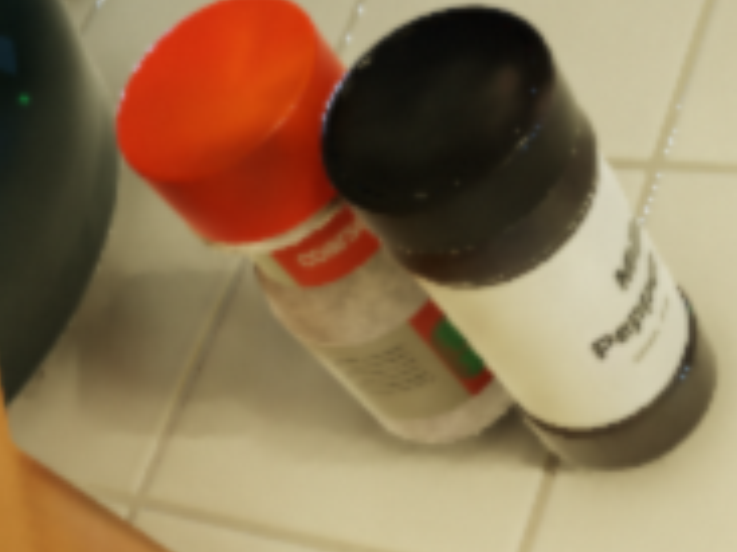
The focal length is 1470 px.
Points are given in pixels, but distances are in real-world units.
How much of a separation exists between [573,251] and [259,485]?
13.4cm

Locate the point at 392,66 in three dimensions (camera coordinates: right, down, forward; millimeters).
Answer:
(4, -37, 264)

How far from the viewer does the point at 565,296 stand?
269 mm

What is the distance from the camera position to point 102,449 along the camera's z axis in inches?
15.63

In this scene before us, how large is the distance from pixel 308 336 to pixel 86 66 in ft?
0.511

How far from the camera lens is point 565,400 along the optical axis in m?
0.297

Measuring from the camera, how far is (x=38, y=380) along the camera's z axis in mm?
423

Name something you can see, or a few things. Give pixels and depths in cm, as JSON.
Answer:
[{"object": "spice bottle", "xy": [585, 392], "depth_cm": 29.4}]

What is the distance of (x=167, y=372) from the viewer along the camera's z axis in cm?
40.1

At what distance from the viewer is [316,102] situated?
0.265 meters

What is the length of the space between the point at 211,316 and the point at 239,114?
0.147 m

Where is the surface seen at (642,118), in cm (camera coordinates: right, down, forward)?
(6.9, -4.0, 37.2)

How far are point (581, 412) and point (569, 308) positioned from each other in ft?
0.122

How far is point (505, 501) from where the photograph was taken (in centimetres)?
33.2

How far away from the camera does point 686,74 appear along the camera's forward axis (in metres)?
0.374
